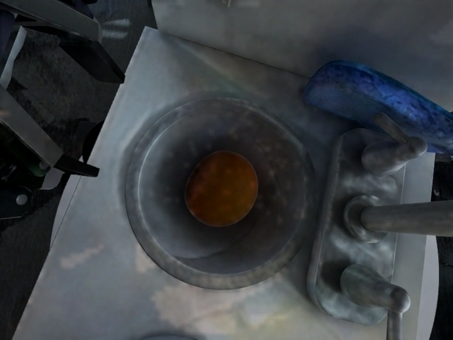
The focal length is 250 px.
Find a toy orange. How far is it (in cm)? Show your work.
Location: (217, 178)
Opposite edges: (205, 223), (239, 154)
Apparent span = √((239 - 205)² + (223 - 154)²) = 77 px
Physical span ≈ 7.0 cm
Distance = focal length × physical span / apparent span = 250 × 7.0 / 77 = 22.7 cm
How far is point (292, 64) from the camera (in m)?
0.23
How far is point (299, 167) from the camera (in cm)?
22.9
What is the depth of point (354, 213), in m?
0.20
